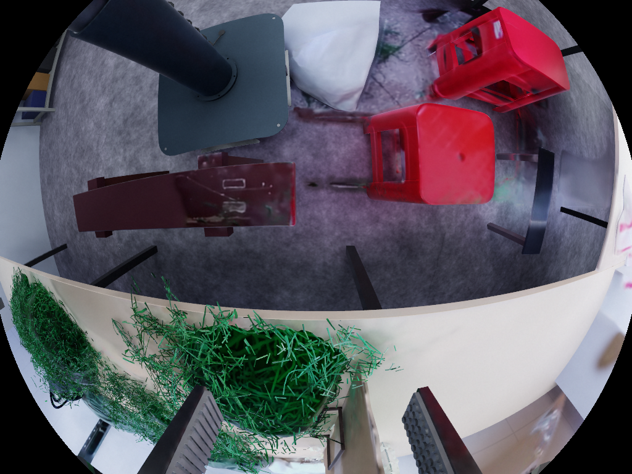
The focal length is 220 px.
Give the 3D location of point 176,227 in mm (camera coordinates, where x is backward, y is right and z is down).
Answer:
(-500, -358, -25)

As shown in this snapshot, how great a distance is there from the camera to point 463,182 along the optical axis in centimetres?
53.0

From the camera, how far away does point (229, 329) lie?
0.269m

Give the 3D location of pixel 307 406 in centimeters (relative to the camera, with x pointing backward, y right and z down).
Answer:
(-25.6, -1.3, 24.2)

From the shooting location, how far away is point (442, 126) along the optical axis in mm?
485

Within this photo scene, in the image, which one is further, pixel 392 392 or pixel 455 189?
pixel 455 189

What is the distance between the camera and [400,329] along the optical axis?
271 millimetres

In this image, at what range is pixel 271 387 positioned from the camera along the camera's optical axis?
247 millimetres

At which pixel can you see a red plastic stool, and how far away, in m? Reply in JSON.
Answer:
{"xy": [497, 60], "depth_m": 0.410}

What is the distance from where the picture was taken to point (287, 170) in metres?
0.461

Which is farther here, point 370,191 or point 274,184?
point 370,191

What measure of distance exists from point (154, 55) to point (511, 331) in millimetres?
924

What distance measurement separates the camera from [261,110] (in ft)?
2.141

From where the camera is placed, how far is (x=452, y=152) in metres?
0.506

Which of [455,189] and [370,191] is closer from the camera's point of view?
[455,189]

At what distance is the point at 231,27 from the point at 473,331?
1.135 m

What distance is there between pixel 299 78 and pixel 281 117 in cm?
30.2

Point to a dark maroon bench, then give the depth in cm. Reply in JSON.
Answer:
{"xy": [163, 205], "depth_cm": 48.2}

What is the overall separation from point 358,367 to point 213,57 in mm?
806

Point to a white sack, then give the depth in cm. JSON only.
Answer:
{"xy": [323, 55], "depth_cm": 65.8}
